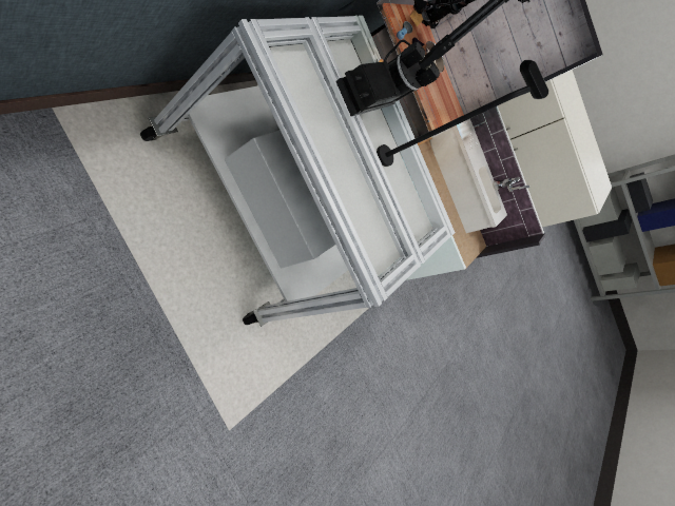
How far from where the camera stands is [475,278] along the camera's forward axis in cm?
238.7

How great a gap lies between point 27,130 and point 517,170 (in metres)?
1.437

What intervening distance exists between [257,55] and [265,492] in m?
1.203

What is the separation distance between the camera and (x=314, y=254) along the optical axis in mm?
1114

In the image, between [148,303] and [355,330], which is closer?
[148,303]

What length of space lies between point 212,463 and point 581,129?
201.6 centimetres

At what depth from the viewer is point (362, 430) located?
1569 millimetres

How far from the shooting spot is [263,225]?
118.2cm

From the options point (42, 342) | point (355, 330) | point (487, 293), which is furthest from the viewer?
point (487, 293)

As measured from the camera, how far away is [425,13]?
1.157 metres

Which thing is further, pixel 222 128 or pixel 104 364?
pixel 222 128

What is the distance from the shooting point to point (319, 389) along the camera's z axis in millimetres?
1470

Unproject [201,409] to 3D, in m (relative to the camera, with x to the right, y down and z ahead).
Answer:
(-0.382, 0.443, 1.179)

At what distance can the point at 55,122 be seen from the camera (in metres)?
1.073

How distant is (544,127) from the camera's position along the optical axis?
1786 mm

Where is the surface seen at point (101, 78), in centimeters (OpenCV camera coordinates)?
(-59.3, -44.0, 105.7)

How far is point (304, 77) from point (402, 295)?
45.96 inches

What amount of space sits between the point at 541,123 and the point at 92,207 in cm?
174.2

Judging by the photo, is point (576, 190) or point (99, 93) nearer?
point (99, 93)

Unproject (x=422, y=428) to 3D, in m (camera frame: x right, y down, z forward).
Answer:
(0.376, 0.772, 1.808)

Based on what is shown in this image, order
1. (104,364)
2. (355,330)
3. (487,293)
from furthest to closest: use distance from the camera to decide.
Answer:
(487,293), (355,330), (104,364)

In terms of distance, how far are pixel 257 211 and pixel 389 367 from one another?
942 millimetres

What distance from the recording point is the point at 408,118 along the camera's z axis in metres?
1.307
